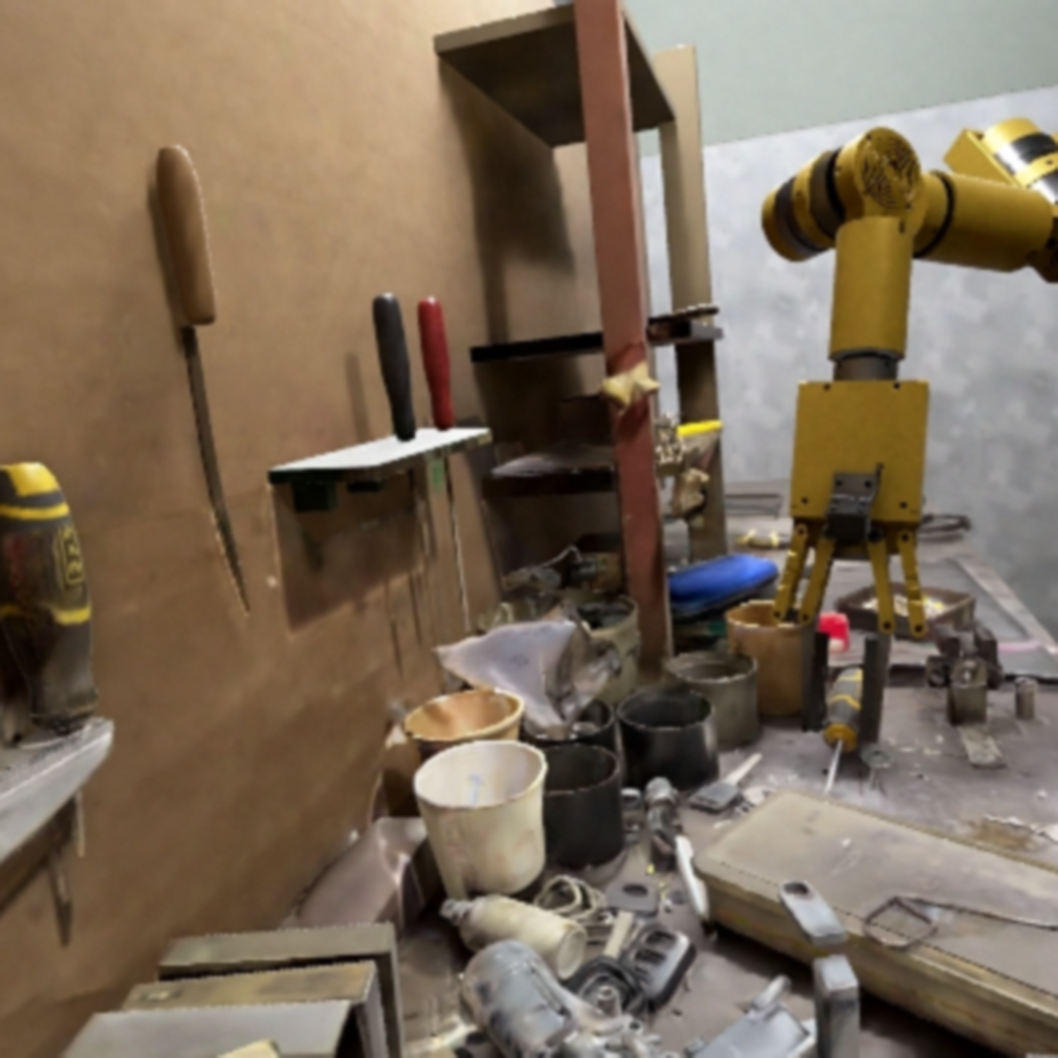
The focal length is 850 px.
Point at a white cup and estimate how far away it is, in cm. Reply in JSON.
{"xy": [488, 858], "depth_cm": 44.8}
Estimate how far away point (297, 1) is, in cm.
52.1
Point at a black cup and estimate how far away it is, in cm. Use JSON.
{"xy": [683, 741], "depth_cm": 56.2}
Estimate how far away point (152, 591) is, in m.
0.381
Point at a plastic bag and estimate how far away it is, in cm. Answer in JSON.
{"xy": [556, 675], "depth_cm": 57.9}
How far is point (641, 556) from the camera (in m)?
0.750
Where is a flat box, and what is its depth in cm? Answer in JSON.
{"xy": [837, 847], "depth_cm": 43.3}
